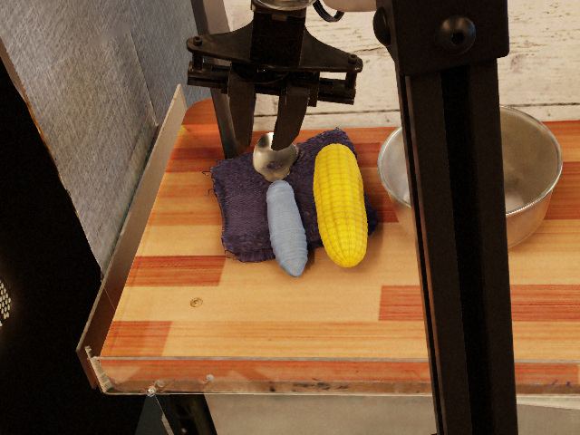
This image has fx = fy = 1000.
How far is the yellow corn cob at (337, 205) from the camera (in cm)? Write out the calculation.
Real span ≈ 3.1 cm
Opposite edges: (316, 208), (364, 202)
Span in pixels = √((364 − 316)² + (208 − 202)²) = 48 px
Distance from the camera = focal length × real span ÷ span in pixels = 1000 × 3.1 ÷ 48 = 64.6 cm
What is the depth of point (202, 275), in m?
0.663
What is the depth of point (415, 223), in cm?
25.6
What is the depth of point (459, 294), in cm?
25.2
